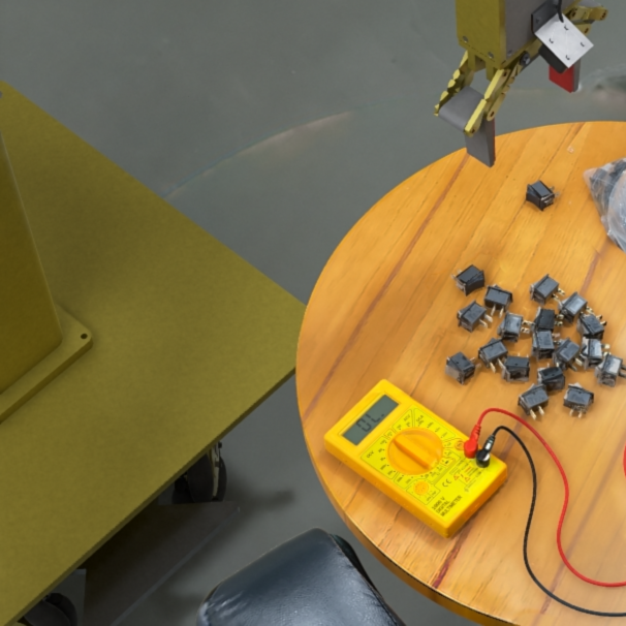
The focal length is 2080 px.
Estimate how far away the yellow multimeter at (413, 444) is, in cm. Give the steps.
Physical span ≈ 12.4 cm
Endpoints: (357, 403), (486, 499)
Span in pixels = sqrt((486 - 357)^2 + (499 - 403)^2) = 161 px
Depth = focal length * physical span / span in pixels = 2080 * 12.4 / 161 = 160.2 cm
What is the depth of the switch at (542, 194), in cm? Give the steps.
Physical span ≈ 2.6 cm
Endpoints: (528, 184), (553, 203)
Span in pixels = sqrt((553 - 528)^2 + (203 - 184)^2) = 31 px
Depth = focal length * physical span / span in pixels = 2080 * 2.6 / 31 = 174.5 cm
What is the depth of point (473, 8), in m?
1.39
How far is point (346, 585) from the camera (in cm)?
148.3
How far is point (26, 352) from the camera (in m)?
1.93
